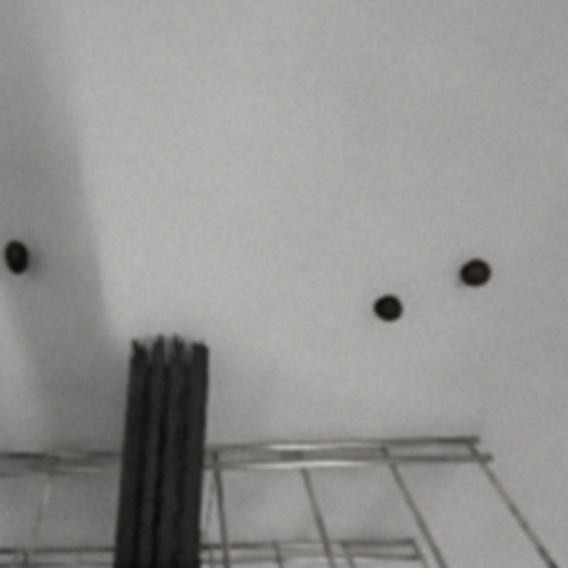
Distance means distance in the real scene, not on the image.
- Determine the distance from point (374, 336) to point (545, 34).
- Roughly 8.6 centimeters.
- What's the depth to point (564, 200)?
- About 14.6 centimeters.
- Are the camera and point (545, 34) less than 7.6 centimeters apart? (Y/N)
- N.
